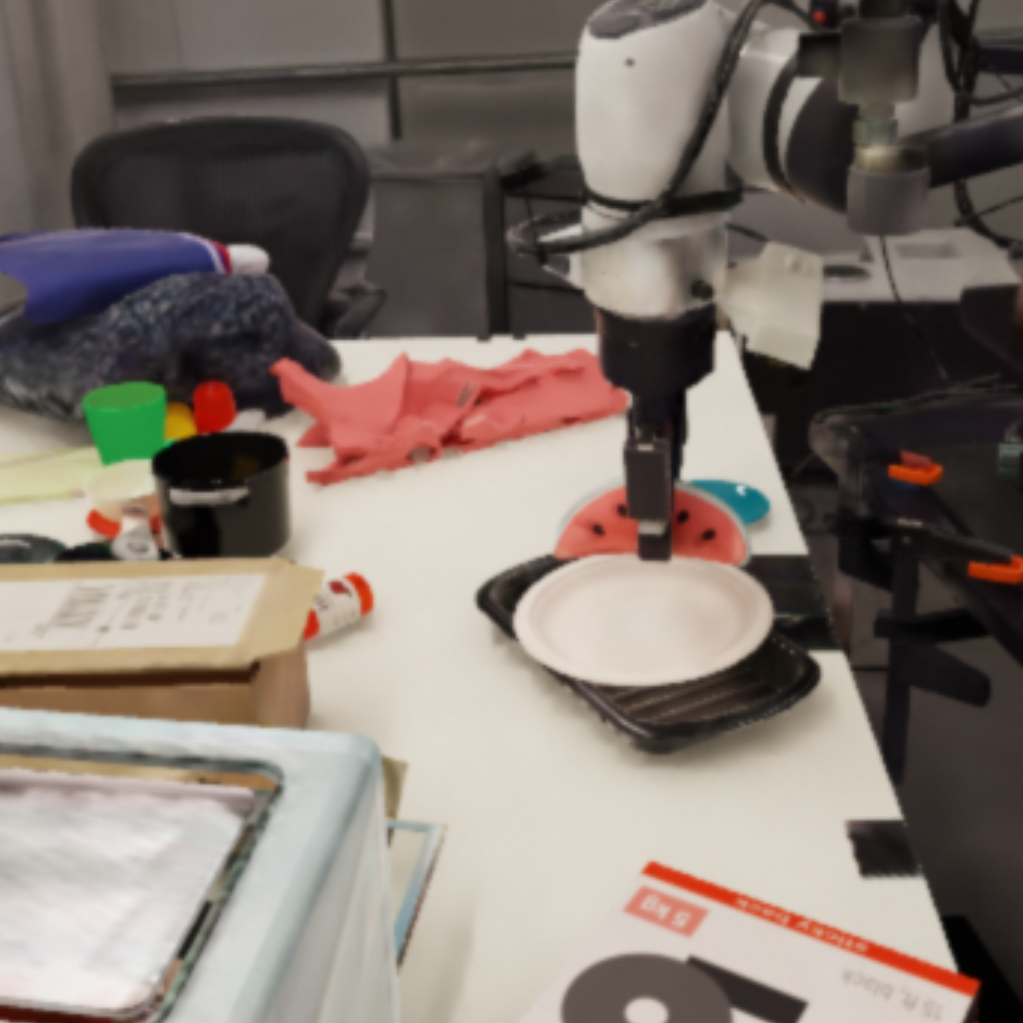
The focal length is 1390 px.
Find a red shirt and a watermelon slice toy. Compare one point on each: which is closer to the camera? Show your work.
Red shirt: pixel (362, 439), depth ≈ 129.9 cm
Watermelon slice toy: pixel (699, 535), depth ≈ 91.3 cm
Compare the depths: 91.3 < 129.9
Closer: watermelon slice toy
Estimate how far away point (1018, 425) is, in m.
1.331
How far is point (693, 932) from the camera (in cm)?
63.9
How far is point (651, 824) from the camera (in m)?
0.803
